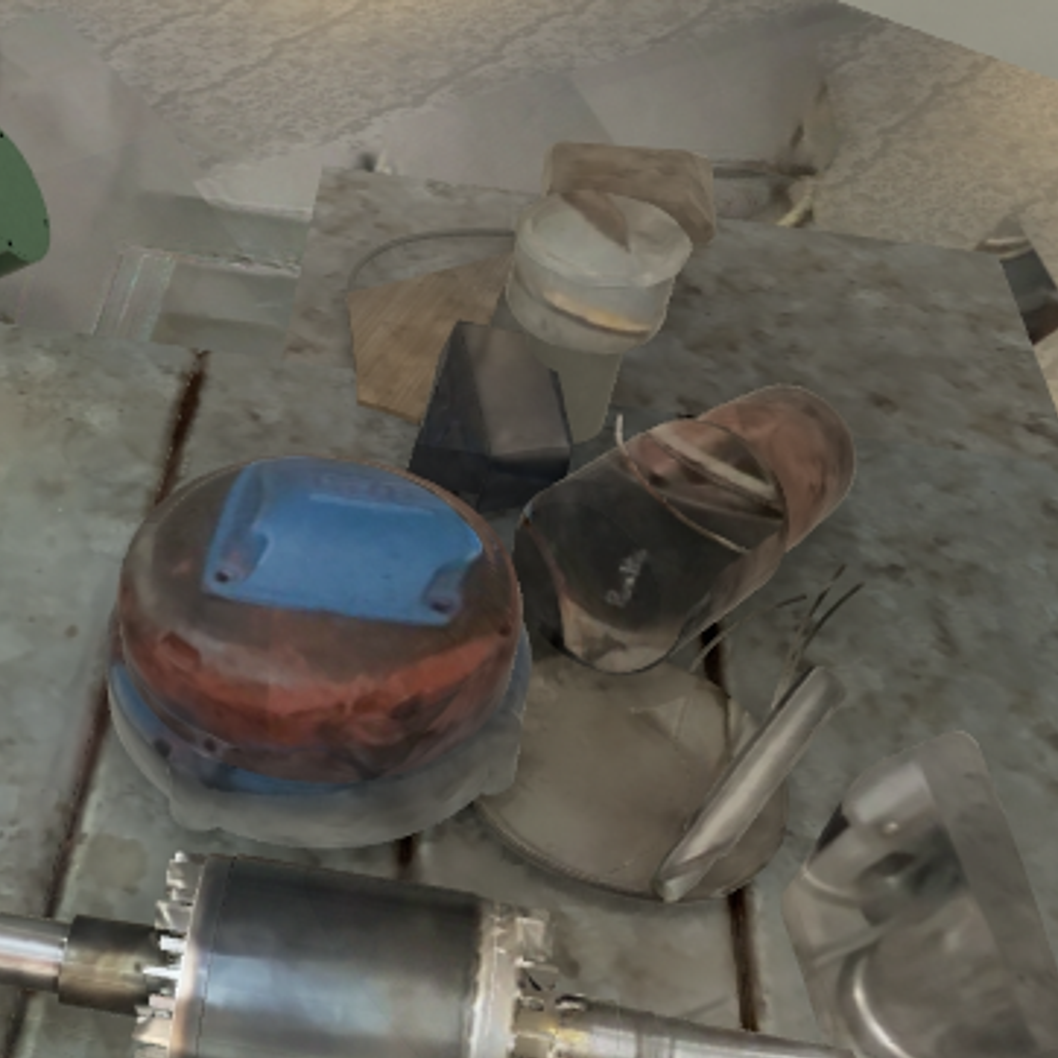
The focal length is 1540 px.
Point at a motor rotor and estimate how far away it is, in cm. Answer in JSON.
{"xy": [311, 1021], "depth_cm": 68.3}
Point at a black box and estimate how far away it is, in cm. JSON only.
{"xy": [483, 381], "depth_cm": 110.6}
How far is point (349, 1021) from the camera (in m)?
0.68
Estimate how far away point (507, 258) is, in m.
1.32
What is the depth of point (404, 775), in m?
0.85
